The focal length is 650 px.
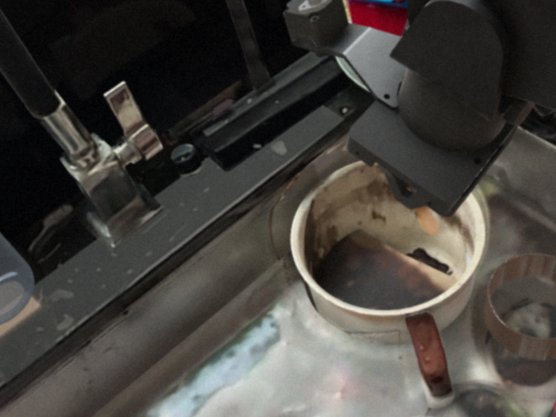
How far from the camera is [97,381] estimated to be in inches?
20.58

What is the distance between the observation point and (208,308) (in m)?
0.57

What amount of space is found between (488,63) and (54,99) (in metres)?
0.29

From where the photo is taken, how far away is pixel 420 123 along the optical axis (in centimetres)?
32.2

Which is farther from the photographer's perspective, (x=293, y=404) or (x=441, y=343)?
(x=293, y=404)

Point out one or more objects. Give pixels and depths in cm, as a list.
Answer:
- brown glass [500,330]: 49.2 cm
- long black bar [236,139]: 53.6 cm
- tap [119,194]: 49.9 cm

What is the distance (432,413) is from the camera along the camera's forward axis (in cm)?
48.6

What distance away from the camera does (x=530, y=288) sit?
0.53 metres

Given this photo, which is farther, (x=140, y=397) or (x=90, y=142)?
(x=140, y=397)

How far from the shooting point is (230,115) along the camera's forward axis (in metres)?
0.55

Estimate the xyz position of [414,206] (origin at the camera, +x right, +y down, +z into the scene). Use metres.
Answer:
(0.088, -0.001, 0.415)

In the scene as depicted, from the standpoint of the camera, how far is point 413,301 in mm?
572

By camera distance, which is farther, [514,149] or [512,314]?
[514,149]

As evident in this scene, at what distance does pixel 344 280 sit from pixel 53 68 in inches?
12.03

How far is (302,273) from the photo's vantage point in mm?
510

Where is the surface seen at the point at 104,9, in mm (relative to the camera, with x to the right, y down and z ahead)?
(-128, -147, 481)

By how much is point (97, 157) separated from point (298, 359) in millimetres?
227

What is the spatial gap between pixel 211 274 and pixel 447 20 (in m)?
0.35
